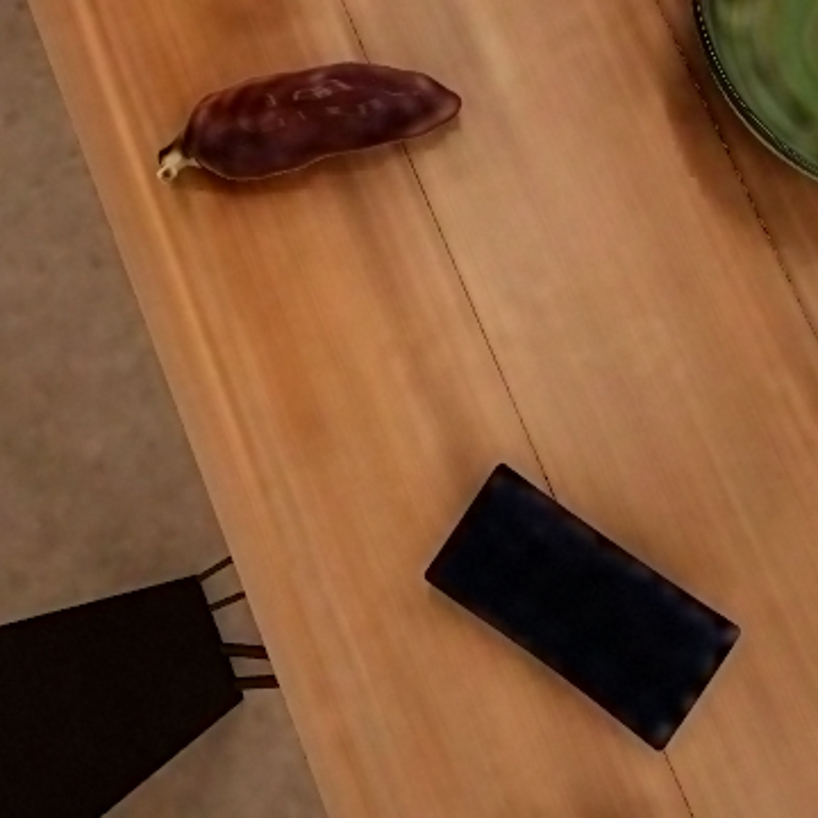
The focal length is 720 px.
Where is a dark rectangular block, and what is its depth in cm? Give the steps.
Location: (551, 601)
Endpoints: (459, 522), (702, 691)
Span in the image = sqrt((702 - 459)^2 + (691 - 522)^2) = 296 px
True span ≈ 12.5 cm
Depth = focal length * true span / span in the image = 720 * 12.5 / 296 = 30.4 cm
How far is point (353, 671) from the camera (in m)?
0.331
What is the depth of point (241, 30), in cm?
37.0
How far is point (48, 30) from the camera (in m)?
0.368
